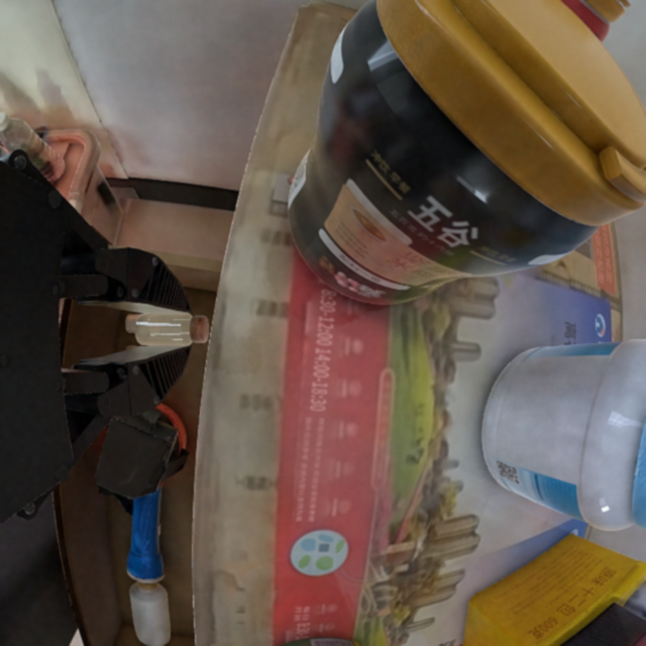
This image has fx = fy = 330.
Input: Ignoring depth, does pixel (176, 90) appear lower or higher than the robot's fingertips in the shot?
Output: In the shot, pixel (176, 90) appears higher than the robot's fingertips.
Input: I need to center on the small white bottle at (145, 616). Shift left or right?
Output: That's left.
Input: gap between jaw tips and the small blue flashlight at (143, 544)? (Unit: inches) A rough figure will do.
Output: Something like 12 inches.
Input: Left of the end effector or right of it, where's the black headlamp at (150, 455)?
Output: Going by the photo, left.
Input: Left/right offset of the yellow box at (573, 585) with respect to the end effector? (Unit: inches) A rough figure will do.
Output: Close to 14 inches to the right.
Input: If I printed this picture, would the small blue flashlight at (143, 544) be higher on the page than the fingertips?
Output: No.
